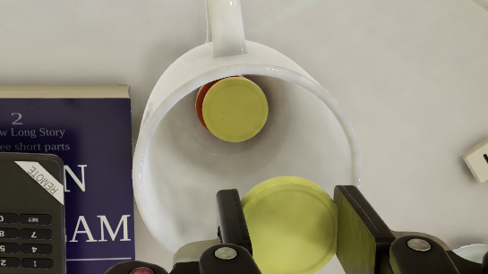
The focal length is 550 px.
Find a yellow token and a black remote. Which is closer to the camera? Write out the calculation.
Yellow token: at (235, 113), depth ≈ 27.5 cm
Black remote: at (24, 237), depth ≈ 24.8 cm
Depths: 24.8 < 27.5
Closer: black remote
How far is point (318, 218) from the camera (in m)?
0.164
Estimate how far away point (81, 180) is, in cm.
26.9
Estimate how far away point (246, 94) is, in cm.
27.2
